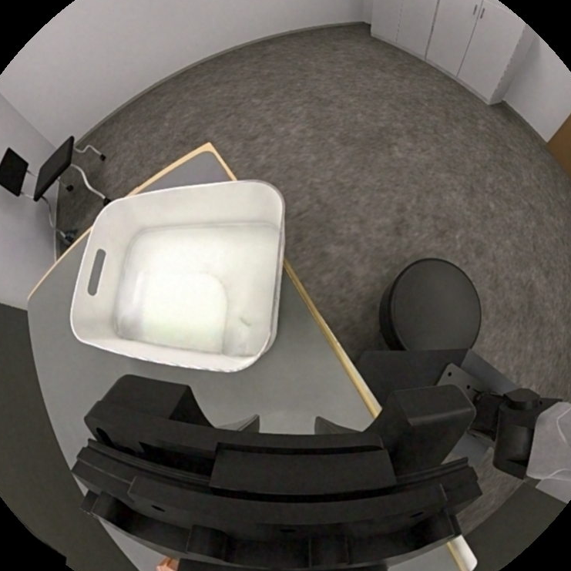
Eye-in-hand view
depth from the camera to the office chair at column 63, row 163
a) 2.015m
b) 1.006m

b)

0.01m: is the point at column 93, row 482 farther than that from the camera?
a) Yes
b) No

a)

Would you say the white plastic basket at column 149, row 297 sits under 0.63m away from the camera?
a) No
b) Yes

b)

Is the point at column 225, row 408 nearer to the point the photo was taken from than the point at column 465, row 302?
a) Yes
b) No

a)

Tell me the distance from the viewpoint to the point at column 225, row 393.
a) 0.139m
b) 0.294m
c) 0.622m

b)

